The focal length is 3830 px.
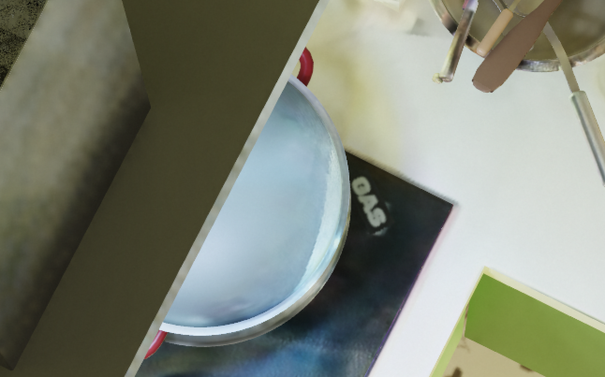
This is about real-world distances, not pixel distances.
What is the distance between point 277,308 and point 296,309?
0.258ft

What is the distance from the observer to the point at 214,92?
3583 millimetres

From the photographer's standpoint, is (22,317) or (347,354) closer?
(22,317)

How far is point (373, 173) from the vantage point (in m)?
4.570

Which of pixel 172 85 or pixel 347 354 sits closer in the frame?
pixel 172 85

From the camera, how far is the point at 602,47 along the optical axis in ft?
14.714

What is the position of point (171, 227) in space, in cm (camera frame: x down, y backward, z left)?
(3.7, -355.9, 12.1)

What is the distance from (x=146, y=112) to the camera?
140.49 inches

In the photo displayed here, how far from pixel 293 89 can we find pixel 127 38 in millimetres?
1071

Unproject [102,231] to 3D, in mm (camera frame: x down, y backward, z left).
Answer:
(40, -3560, 186)

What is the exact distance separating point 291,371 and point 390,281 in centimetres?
15.9

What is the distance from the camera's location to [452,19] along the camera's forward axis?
449.7cm

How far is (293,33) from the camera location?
359.3 cm

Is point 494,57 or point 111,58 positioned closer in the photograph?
point 111,58

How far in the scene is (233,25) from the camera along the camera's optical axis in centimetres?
359.5

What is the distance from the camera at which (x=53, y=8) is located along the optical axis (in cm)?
290.5

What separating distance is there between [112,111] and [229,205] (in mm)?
906
